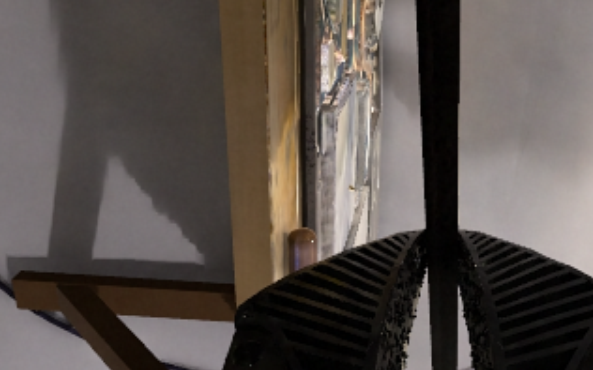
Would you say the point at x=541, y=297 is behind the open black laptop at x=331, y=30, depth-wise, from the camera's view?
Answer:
no
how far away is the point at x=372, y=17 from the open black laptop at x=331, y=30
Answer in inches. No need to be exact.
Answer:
5 inches
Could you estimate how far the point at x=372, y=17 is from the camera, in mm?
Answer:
468 millimeters
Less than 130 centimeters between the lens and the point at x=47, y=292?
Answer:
yes
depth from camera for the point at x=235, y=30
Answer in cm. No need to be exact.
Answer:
29 centimeters
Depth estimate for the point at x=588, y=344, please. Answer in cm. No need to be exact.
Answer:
10 centimeters
